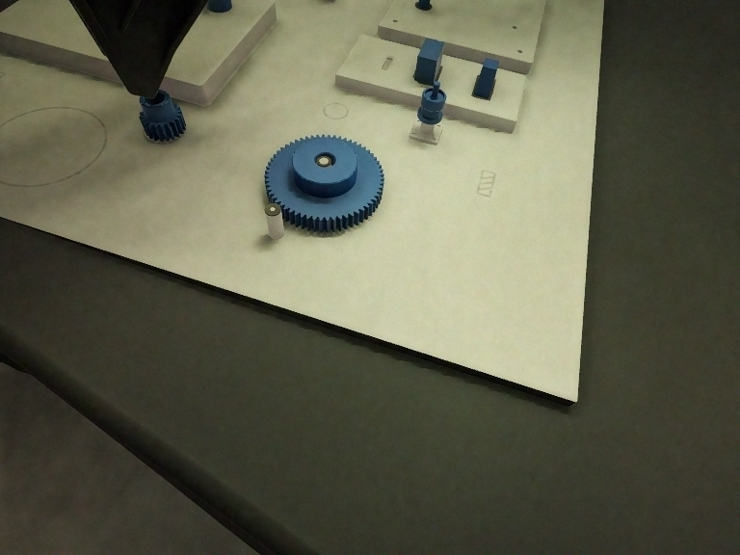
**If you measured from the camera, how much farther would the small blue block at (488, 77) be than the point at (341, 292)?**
6.4 centimeters.

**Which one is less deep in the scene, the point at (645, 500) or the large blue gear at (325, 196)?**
The point at (645, 500).

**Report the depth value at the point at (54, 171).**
23.9 centimeters.

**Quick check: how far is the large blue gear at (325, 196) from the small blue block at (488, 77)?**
13.3 centimeters.

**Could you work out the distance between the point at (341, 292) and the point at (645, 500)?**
15.0 centimeters.

